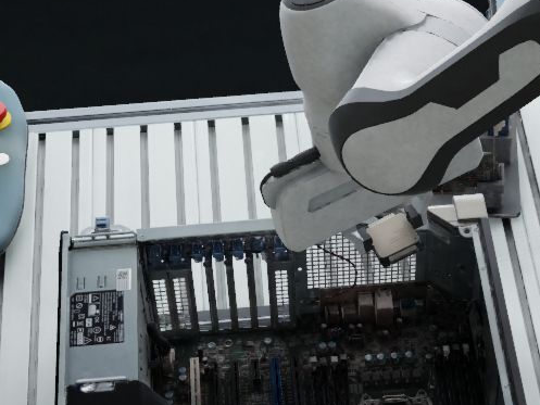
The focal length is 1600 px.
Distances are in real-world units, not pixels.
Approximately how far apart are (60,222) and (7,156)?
0.10 meters

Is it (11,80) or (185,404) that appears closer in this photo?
(185,404)

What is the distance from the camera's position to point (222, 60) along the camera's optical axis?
320.5 centimetres

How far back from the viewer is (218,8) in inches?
130.44

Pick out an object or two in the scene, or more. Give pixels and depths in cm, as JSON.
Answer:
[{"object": "silver processor", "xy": [386, 237], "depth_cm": 149.7}]

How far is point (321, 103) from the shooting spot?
1348 mm

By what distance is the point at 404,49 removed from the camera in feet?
4.13

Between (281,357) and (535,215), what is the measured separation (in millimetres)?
350

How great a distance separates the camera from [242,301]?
5.618 ft

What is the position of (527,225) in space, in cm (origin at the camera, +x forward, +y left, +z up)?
(176.7, -28.6, -2.5)

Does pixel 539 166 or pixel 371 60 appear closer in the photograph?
pixel 371 60

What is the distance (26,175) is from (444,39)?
72.9 centimetres

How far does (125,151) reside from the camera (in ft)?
6.15

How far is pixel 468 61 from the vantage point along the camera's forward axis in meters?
1.15

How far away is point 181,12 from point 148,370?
1.82 m

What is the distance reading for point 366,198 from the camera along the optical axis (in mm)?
1435

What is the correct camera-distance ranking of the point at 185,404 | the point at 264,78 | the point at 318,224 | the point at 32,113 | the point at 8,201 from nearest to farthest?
the point at 318,224, the point at 185,404, the point at 8,201, the point at 32,113, the point at 264,78

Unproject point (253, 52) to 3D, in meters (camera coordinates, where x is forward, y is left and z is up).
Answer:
(3.216, 0.033, 0.301)
